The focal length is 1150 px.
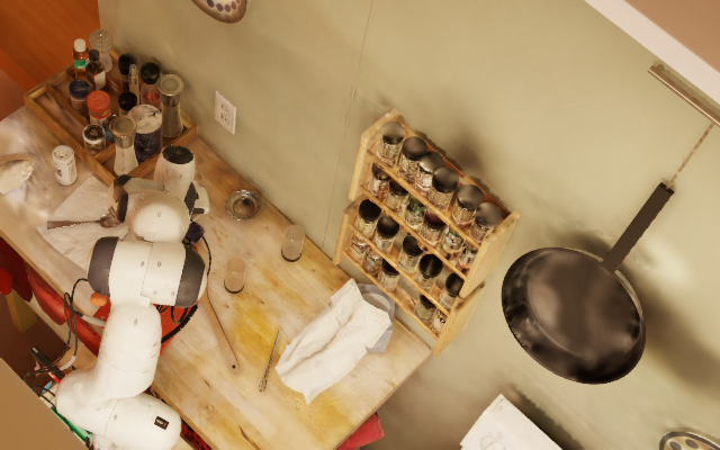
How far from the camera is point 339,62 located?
227.0cm

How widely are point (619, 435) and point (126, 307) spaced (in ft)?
3.468

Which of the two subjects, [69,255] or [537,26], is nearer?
[537,26]

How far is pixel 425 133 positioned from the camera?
2204 millimetres

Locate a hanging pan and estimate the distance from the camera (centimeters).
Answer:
[576, 325], 205.7 centimeters

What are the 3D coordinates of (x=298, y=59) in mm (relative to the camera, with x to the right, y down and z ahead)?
(-127, -344, 2374)

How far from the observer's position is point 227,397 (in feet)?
8.648

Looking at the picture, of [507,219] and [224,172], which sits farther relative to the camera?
[224,172]

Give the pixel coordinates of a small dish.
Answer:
(244, 206)

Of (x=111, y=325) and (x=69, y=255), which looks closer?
(x=111, y=325)

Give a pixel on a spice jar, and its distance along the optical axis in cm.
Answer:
(443, 182), 213.8 cm

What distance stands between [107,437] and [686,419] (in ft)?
3.641

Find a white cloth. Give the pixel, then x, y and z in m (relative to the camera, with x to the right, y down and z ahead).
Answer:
[315, 365], at (-0.100, 0.317, 2.588)

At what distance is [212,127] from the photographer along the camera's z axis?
114.16 inches

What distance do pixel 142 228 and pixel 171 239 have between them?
0.057 meters

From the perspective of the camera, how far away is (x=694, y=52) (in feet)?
5.212

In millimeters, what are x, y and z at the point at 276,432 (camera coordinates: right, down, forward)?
(-191, 473, 2610)

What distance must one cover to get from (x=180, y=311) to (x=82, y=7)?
1957mm

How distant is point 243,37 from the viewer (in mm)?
2487

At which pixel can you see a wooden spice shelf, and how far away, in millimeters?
(369, 144), 2218 millimeters

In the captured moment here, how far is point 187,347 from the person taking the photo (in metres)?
2.684

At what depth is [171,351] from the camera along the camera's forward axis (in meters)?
2.673
